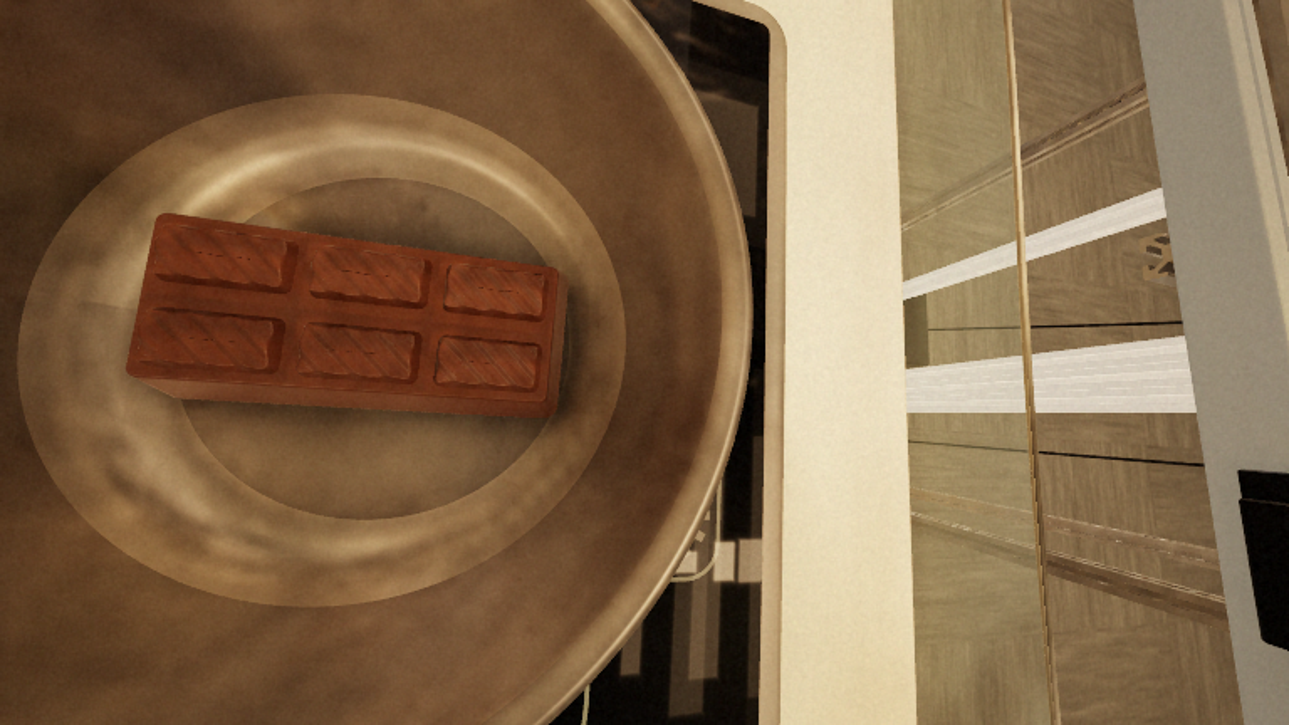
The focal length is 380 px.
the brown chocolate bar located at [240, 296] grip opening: 1.3in
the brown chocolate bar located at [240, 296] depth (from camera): 2.6in
